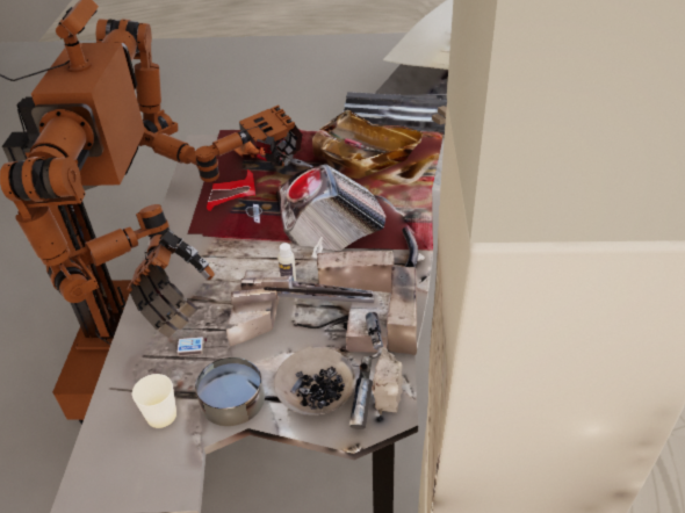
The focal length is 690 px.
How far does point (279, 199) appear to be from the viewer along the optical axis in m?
2.380

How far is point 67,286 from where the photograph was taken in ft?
5.972

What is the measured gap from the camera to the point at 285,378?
177.4cm

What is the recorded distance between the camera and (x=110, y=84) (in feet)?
6.321

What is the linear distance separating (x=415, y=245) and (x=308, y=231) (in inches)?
13.16

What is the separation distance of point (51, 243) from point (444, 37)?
274.9 cm

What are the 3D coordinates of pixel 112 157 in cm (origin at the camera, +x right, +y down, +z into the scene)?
(-64.2, -27.6, 193.0)

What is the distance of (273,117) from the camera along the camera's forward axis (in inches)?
93.60

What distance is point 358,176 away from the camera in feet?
8.023

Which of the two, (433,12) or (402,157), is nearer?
(402,157)

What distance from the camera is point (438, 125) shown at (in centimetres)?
409.9

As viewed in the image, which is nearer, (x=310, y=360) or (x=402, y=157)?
(x=310, y=360)

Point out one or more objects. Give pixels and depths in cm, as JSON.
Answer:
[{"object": "cream cup", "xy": [158, 399], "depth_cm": 174.6}, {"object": "sooty brick", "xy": [403, 302], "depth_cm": 183.3}]

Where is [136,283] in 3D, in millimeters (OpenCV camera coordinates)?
(-532, 70, 1784)

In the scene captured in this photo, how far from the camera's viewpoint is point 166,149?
2.330 m

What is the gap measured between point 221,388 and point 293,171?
1012mm

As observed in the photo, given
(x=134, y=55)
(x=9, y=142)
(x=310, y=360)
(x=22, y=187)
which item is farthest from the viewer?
(x=134, y=55)

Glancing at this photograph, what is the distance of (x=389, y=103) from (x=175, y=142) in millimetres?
1978
